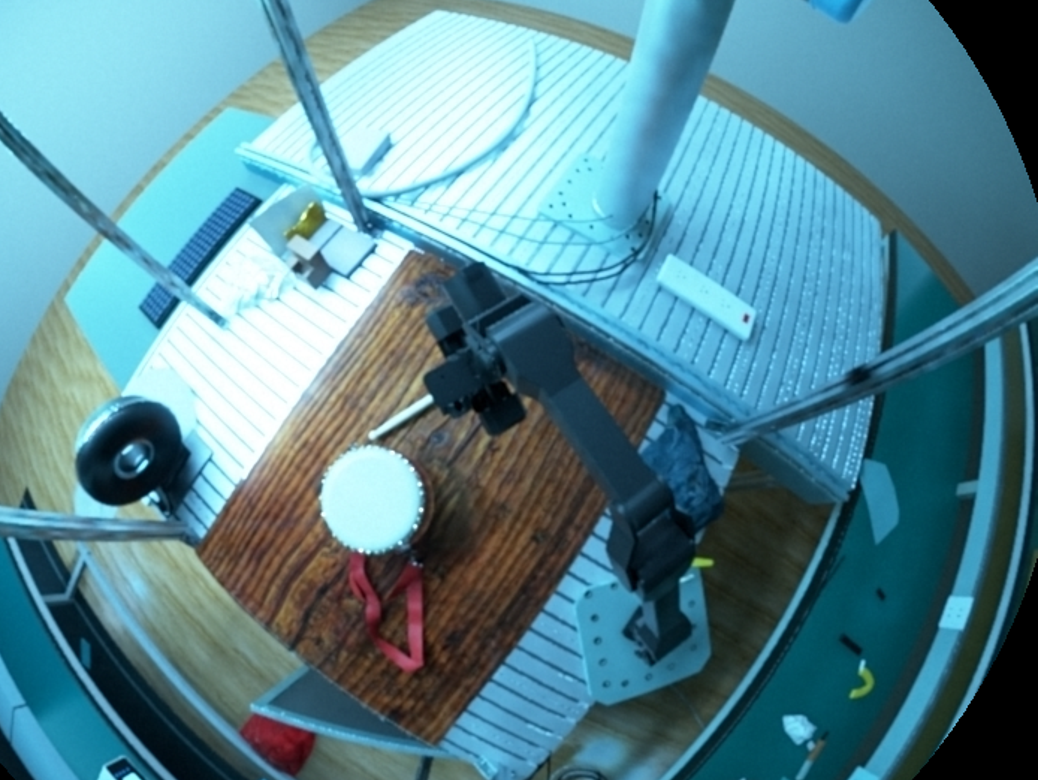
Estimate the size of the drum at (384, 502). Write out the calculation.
Actual size ≈ 17.2 cm
Edge pixels: (323, 487), (431, 514)
Size in pixels = √((431 − 323)² + (514 − 487)²) = 111 px
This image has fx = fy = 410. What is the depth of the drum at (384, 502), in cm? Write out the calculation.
Distance from the camera = focal length × actual size / size in pixels = 410 × 17.2 / 111 = 63.5 cm
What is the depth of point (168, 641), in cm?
125.0
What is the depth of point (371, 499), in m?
0.585
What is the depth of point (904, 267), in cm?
79.1
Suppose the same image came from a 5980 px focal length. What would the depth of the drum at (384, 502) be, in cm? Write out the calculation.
Distance from the camera = focal length × actual size / size in pixels = 5980 × 17.2 / 111 = 926.6 cm
